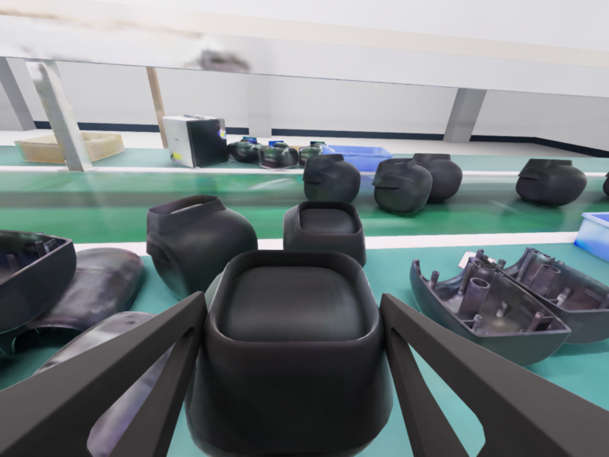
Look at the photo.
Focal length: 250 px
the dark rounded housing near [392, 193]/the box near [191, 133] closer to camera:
dark rounded housing
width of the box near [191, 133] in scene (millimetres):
185
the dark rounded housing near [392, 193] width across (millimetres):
123
